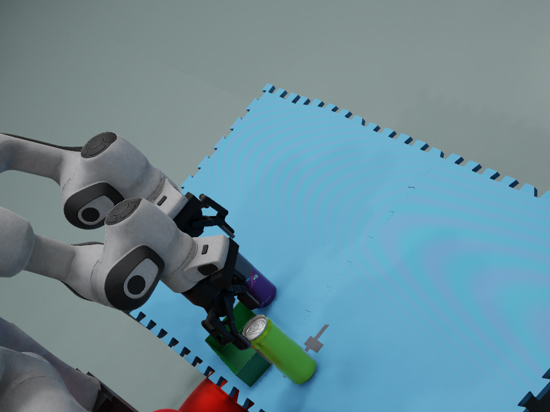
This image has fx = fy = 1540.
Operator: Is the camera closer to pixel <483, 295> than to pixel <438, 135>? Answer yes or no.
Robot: yes
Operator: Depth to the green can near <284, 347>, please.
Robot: about 2.69 m
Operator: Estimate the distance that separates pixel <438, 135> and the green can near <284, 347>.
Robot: about 1.13 m
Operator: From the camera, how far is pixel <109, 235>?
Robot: about 2.50 m
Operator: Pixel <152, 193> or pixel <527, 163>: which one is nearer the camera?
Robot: pixel <152, 193>
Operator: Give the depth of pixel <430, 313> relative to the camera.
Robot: about 2.63 m
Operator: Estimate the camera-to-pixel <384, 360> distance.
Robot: about 2.63 m
